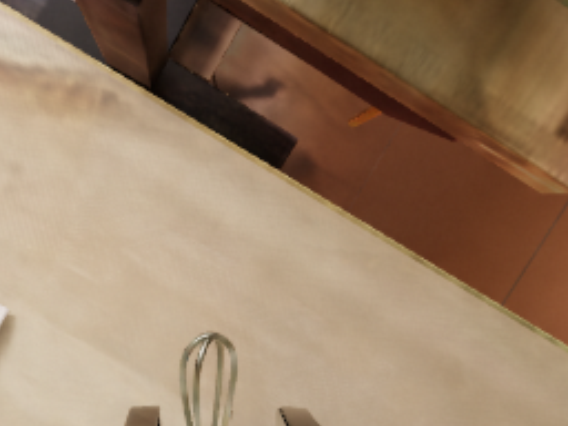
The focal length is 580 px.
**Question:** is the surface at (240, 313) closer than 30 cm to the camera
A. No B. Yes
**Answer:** B.

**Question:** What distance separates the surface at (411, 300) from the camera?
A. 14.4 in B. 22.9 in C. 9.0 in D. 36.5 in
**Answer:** C.

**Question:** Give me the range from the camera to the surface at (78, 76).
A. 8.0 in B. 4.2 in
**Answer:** A.

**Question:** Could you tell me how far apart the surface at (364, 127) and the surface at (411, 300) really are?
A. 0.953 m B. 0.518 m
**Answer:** A.

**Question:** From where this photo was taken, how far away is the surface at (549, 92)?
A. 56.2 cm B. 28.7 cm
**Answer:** B.

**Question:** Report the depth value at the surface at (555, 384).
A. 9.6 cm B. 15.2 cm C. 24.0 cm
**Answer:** C.

